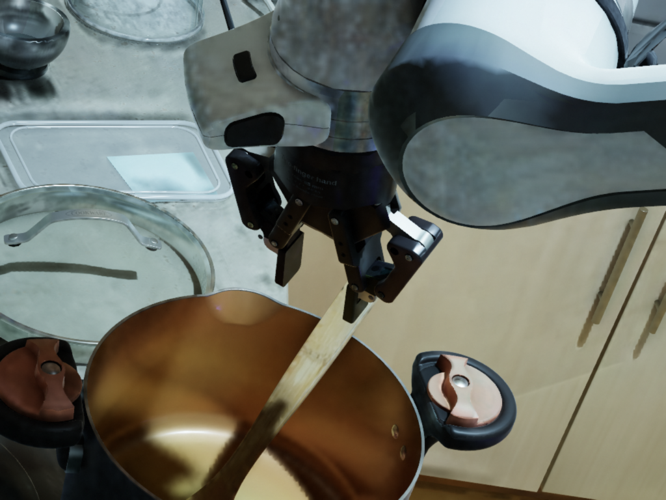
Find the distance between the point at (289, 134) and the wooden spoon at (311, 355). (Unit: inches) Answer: approximately 10.8 inches
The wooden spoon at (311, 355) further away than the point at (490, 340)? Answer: no
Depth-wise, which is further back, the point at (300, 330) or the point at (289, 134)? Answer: the point at (300, 330)
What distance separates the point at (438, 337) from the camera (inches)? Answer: approximately 80.5 inches
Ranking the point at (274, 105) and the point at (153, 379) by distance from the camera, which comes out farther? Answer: the point at (153, 379)
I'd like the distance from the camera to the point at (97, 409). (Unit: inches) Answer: approximately 38.0 inches
